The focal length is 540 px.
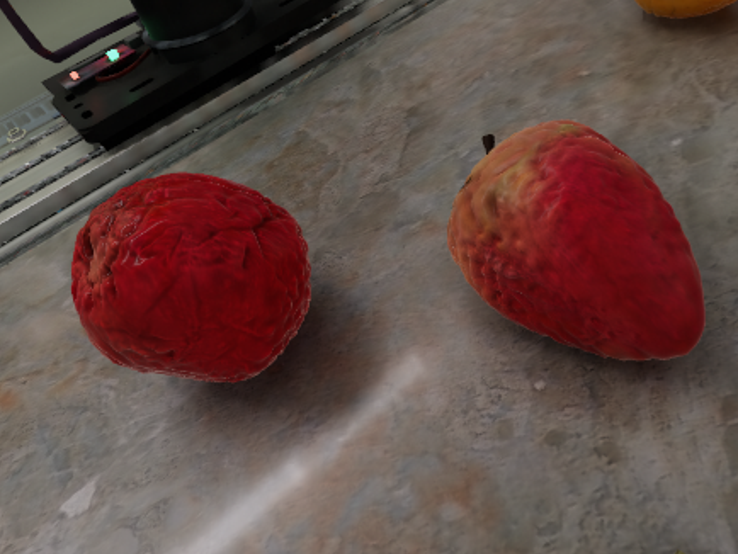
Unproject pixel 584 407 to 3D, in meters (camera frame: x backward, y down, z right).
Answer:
(-0.149, 0.036, 0.060)

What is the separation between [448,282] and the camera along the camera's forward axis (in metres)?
0.190

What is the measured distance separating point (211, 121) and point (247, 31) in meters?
0.060

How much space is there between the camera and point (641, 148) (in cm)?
21.2

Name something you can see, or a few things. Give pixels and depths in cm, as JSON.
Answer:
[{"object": "dark red fruit", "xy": [221, 267], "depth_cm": 14.2}]

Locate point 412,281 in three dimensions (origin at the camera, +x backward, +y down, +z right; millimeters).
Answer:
(-194, 2, 16)

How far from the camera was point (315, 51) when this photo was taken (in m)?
0.354

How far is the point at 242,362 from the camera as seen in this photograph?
15.6 cm

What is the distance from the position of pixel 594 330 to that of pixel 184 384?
0.437 ft

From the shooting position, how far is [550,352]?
16.3 cm

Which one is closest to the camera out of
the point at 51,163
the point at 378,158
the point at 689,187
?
the point at 689,187

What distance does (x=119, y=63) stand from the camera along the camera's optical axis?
34.6 centimetres

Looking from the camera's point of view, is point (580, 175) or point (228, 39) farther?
point (228, 39)

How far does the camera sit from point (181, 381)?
0.188 metres

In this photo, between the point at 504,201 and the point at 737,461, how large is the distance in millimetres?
86

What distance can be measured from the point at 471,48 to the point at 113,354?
0.242 metres

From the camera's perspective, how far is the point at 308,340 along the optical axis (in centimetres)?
18.7

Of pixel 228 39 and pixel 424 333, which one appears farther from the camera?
pixel 228 39
